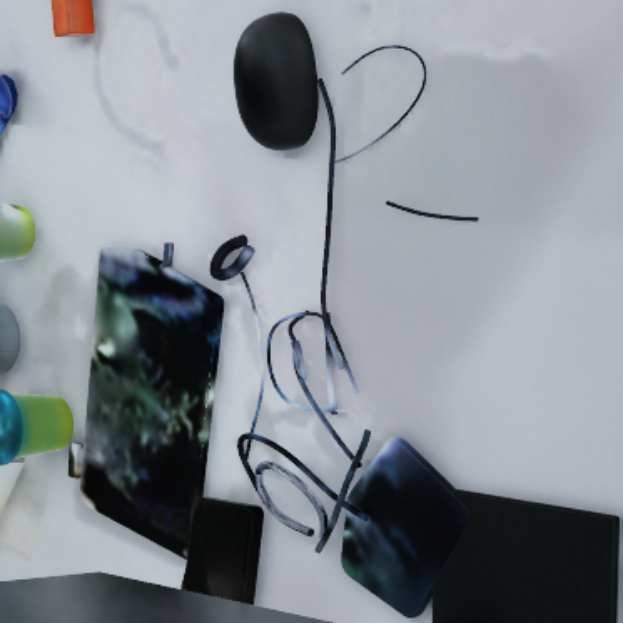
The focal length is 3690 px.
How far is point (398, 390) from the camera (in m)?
3.09
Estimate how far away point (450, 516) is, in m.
3.03
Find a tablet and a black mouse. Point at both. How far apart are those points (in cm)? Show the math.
Tablet: at (157, 378), depth: about 334.3 cm
Black mouse: at (263, 107), depth: about 315.6 cm
Gap in the image plane: about 24.9 cm
Depth gap = 334.3 - 315.6 = 18.7 cm
Distance = sqrt(gap in the image plane^2 + depth gap^2) = sqrt(24.9^2 + 18.7^2) = 31.1 cm
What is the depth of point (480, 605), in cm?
300.8
